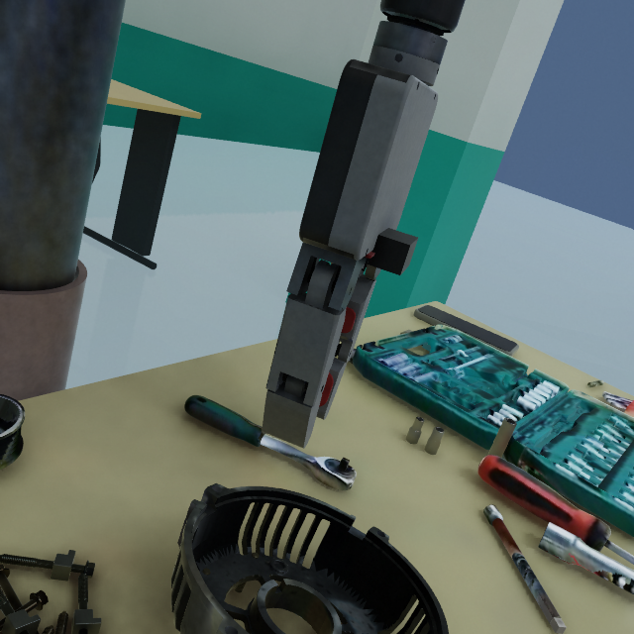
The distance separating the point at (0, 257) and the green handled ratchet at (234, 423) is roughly 222 mm.
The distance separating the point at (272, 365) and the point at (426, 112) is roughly 207 mm.
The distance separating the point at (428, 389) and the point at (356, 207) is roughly 349 mm.
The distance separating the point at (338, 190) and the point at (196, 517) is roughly 201 mm.
